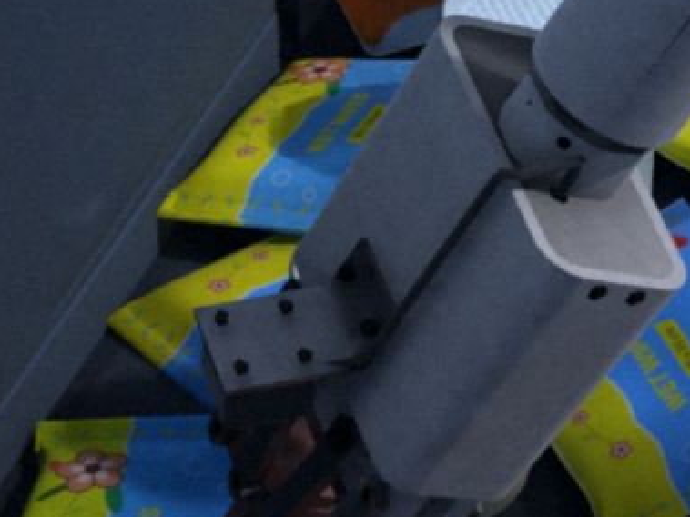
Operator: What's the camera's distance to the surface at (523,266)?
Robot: 753mm
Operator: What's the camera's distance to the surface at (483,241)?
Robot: 767mm
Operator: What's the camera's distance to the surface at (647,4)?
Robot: 734mm
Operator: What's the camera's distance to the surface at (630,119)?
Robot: 751mm
